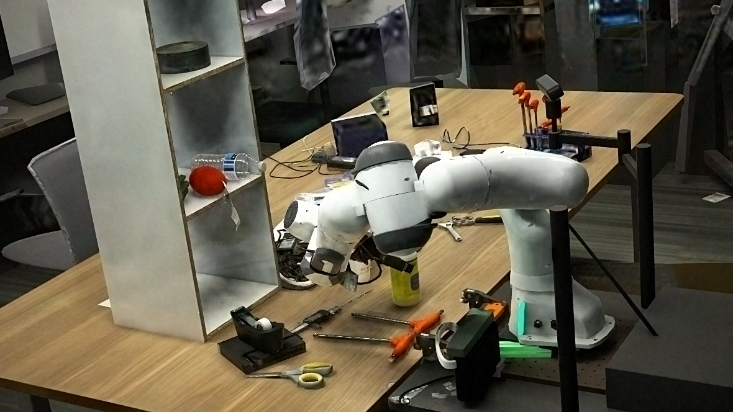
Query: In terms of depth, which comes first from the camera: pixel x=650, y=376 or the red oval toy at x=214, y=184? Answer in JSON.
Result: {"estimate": "pixel x=650, y=376"}
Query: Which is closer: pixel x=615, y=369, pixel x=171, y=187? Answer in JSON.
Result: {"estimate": "pixel x=615, y=369"}
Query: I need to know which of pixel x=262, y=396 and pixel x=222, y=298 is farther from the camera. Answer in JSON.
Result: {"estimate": "pixel x=222, y=298"}
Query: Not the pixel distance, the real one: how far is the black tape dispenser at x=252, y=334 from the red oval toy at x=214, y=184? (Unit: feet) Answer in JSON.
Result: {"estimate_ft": 1.2}
